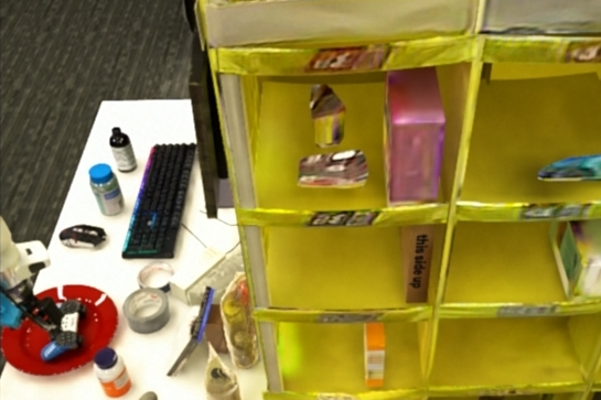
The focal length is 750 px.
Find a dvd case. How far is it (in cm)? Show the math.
Pixel: (188, 342)
Opposite edges: (179, 371), (204, 288)
Span in the image = sqrt((204 - 179)^2 + (371 - 288)^2) = 87 px
Physical span ≈ 18.6 cm
Depth = focal length * physical span / span in the image = 750 * 18.6 / 87 = 160.3 cm
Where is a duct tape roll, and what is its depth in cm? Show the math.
Pixel: (153, 296)
Opposite edges: (125, 317), (168, 303)
Span in the image = sqrt((168 - 125)^2 + (317 - 303)^2) = 45 px
Physical span ≈ 9.9 cm
Depth = focal length * physical span / span in the image = 750 * 9.9 / 45 = 165.0 cm
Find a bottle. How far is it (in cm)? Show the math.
Pixel: (106, 194)
Opposite edges: (97, 163), (115, 215)
Span in the image = sqrt((115 - 97)^2 + (215 - 163)^2) = 55 px
Physical span ≈ 14.6 cm
Depth = focal length * physical span / span in the image = 750 * 14.6 / 55 = 199.1 cm
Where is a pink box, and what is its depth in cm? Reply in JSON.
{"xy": [424, 138], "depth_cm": 97.1}
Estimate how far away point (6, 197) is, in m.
3.140
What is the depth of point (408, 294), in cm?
122.7
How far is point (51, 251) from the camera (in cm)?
191.4
